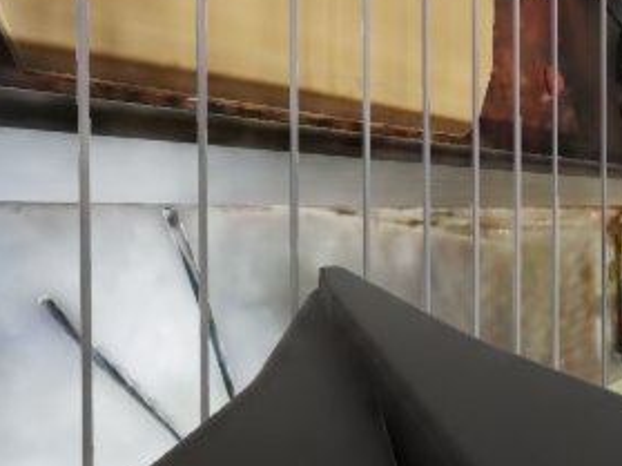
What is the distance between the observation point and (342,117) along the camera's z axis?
0.895ft

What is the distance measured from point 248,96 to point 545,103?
25.8cm

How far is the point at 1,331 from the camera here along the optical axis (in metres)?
0.328

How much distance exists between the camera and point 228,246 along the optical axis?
43.0 cm

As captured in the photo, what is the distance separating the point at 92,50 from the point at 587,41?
15.38 inches

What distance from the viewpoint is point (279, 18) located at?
0.247 metres

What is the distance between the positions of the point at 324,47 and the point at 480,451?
25.7 centimetres

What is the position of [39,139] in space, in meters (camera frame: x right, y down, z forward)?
(-0.048, -0.017, 0.107)

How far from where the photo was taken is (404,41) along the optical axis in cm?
30.1

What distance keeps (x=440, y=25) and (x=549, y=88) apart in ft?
0.408

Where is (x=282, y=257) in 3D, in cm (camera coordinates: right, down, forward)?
(-2.2, 1.8, 46.4)

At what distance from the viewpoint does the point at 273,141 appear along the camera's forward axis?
0.128 m

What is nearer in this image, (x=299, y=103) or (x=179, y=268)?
(x=299, y=103)

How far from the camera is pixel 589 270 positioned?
831 mm

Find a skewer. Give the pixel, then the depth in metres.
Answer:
(475,277), 0.178 metres

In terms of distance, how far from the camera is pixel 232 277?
1.422 feet

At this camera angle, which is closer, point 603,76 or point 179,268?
point 603,76
